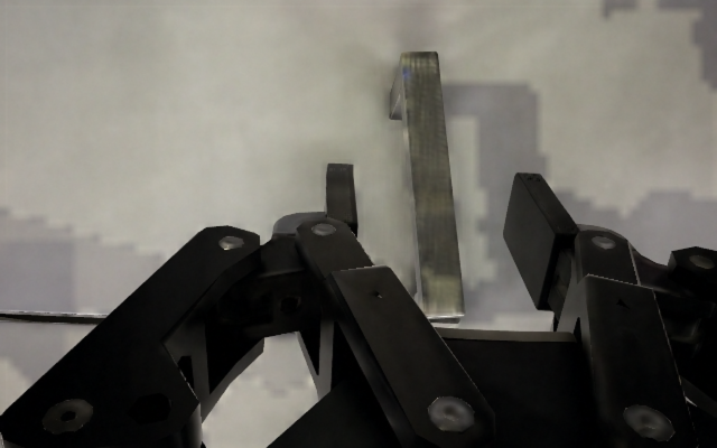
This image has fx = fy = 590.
Prompt: How far away from the viewer does the point at (x=711, y=160) sit, in centimeters? Just the number.
Response: 22.5

Prompt: Give an estimate of the distance between the point at (x=711, y=160) and the point at (x=589, y=159). Report lengths in centimeters. Just the number.
Response: 4.8

Prompt: Is the point at (x=143, y=420) located more distant from the camera compared to the point at (x=589, y=159)? True or false?
Response: false

Prompt: camera to the point at (x=5, y=398) distance pls
Report lengths in centimeters. Just the number.
Response: 19.1

